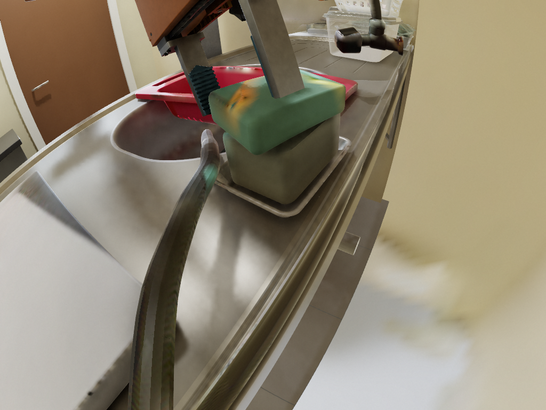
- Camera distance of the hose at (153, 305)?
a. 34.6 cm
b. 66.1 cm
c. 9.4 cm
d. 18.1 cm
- c
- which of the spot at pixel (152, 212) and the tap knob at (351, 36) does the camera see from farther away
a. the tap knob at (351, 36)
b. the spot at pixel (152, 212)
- a
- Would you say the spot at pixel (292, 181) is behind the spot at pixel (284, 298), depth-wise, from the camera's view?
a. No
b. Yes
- b
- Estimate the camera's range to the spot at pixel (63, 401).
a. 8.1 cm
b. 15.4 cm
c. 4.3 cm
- a
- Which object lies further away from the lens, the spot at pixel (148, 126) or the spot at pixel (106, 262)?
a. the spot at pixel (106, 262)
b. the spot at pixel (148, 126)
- b
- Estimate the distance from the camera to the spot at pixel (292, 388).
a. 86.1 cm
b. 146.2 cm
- a
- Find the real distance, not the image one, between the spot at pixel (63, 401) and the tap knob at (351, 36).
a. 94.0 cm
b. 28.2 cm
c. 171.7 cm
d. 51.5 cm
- d
